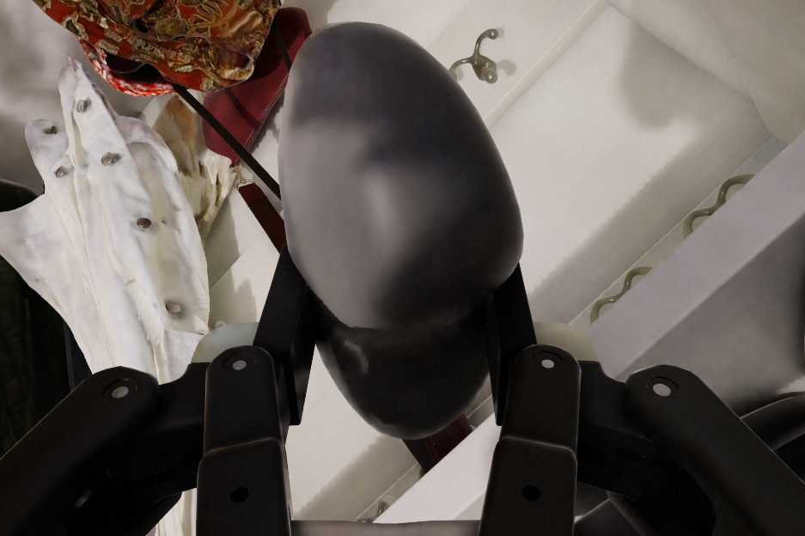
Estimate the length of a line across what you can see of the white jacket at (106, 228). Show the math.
True size ≈ 23.8 cm
Edge pixels: (31, 288), (178, 172)
Apparent size = √((178 - 31)² + (288 - 172)²) = 187 px
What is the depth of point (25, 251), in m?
0.863
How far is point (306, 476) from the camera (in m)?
0.656
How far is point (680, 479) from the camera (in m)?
0.120
